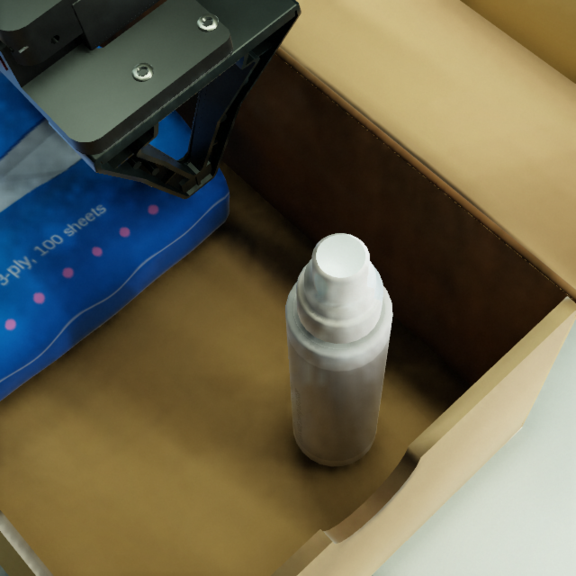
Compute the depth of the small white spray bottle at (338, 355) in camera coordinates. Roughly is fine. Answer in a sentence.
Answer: The distance from the camera to the small white spray bottle at (338, 355) is 10 inches.
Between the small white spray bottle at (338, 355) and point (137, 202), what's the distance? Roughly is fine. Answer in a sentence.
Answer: A straight line from the small white spray bottle at (338, 355) to point (137, 202) would be 5 inches long.
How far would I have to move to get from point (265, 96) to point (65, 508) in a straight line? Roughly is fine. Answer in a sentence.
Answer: The real-world distance between point (265, 96) and point (65, 508) is approximately 6 inches.
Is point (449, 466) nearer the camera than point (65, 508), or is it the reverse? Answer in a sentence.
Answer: When point (449, 466) and point (65, 508) are compared by distance to the camera, the closer is point (449, 466).
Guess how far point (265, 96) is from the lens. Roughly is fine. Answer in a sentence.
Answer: The camera's distance to point (265, 96) comes out to 13 inches.
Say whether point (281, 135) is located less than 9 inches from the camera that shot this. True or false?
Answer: False
